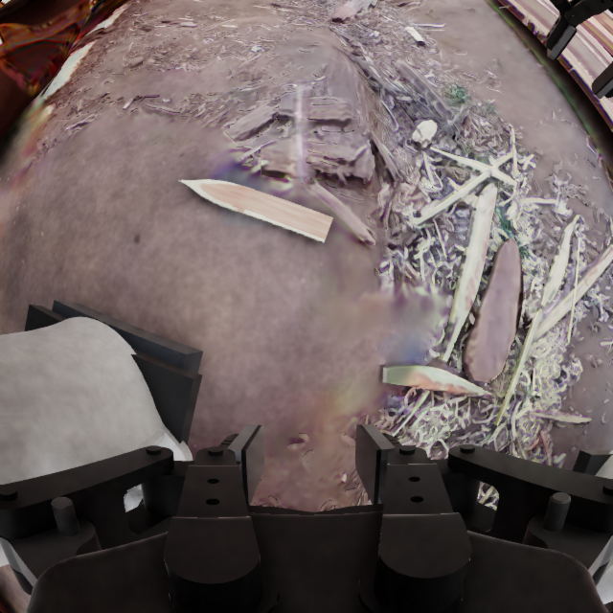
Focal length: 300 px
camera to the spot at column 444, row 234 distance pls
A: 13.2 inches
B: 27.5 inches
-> A: 13.2 inches
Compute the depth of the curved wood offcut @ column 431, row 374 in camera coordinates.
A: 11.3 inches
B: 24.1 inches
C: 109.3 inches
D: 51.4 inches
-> A: 11.3 inches
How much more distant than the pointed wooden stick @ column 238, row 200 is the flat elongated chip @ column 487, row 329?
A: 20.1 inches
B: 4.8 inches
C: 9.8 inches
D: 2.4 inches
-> D: 2.4 inches
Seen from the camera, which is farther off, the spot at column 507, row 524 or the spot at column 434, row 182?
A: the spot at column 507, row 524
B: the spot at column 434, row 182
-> B: the spot at column 434, row 182
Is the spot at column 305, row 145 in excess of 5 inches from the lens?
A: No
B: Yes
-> B: Yes
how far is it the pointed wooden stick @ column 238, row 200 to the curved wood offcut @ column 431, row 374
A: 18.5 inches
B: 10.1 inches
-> B: 10.1 inches
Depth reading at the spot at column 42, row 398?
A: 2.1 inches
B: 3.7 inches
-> B: 3.7 inches
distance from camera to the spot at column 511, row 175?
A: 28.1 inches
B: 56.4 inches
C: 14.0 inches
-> C: 14.0 inches
